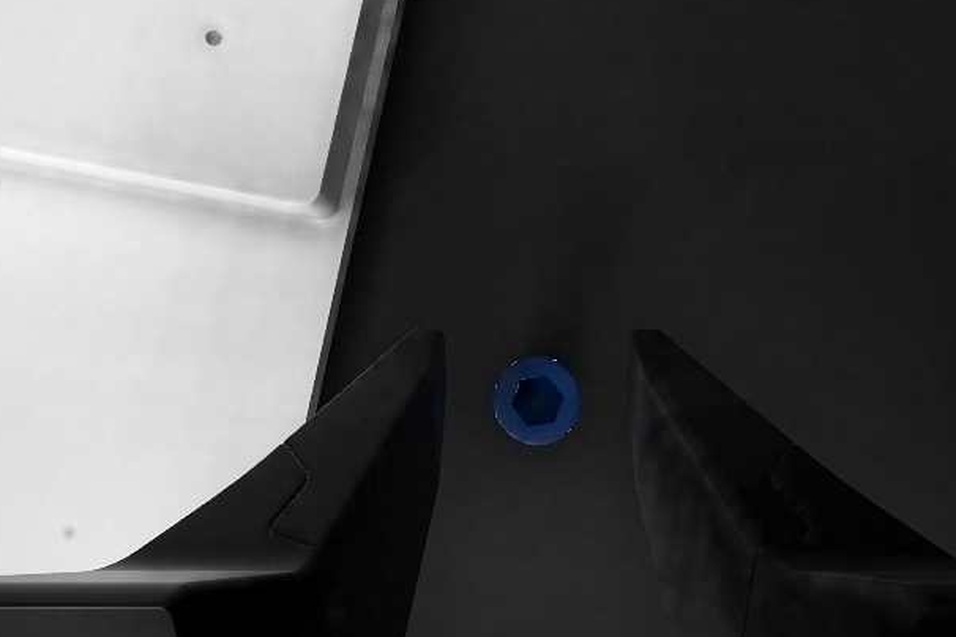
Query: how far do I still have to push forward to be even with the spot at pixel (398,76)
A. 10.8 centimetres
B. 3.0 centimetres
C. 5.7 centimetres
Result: C.
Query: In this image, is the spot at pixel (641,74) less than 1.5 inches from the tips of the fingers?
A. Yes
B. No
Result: B.
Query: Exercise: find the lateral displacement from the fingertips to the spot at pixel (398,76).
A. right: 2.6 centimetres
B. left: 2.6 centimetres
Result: B.
